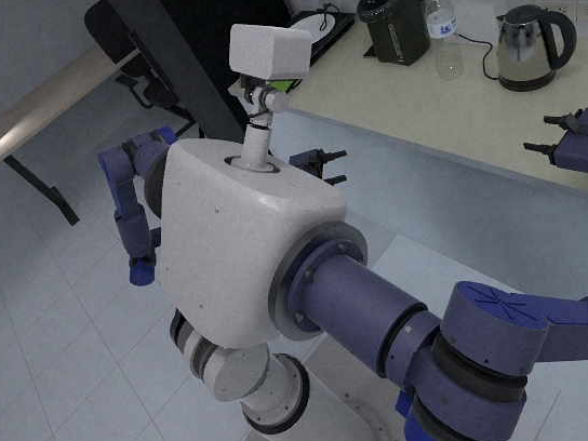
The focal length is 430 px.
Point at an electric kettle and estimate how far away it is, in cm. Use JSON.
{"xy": [529, 51], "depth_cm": 123.2}
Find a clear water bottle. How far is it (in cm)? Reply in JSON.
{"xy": [442, 13], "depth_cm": 132.6}
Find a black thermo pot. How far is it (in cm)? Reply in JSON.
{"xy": [398, 39], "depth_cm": 157.8}
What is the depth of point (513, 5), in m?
1.47
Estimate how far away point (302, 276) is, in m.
0.51
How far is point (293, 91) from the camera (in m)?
1.87
